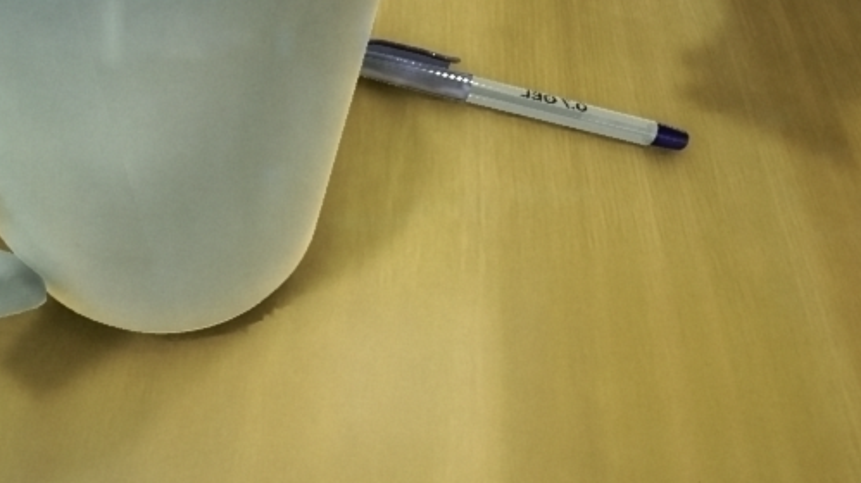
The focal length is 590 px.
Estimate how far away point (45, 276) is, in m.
0.131
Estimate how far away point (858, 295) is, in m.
0.216
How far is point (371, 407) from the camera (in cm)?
16.5
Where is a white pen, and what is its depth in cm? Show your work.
Location: (584, 116)
Edges: (471, 89), (688, 143)
Span in the image = sqrt((688 - 471)^2 + (143 - 89)^2) = 224 px
Real span ≈ 8.8 cm
Distance from the camera = focal length * real span / span in the image = 590 * 8.8 / 224 = 23.2 cm
